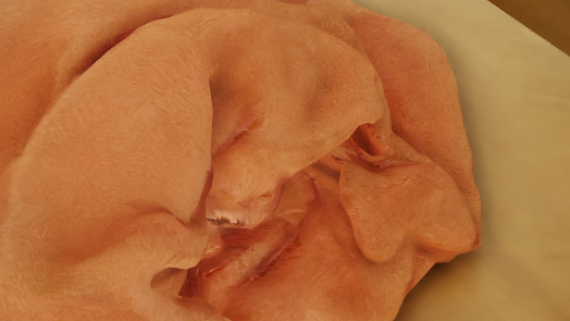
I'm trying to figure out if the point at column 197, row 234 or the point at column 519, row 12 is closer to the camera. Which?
point at column 197, row 234
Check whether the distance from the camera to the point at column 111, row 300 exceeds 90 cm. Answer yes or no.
no
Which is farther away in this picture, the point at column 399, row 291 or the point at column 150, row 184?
point at column 399, row 291
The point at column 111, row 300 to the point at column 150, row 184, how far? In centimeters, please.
5.7
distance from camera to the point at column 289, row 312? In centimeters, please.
70.9
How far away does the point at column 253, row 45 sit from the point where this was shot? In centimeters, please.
69.6
